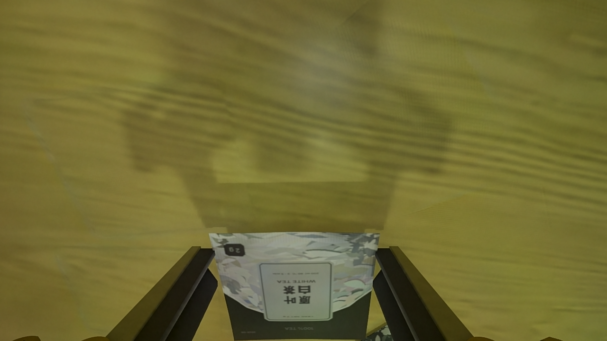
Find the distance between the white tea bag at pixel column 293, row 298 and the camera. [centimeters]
Approximately 17.7cm.
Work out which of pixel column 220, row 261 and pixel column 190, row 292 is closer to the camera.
The closer one is pixel column 190, row 292.
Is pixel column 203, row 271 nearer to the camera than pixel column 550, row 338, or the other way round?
Pixel column 550, row 338 is nearer.
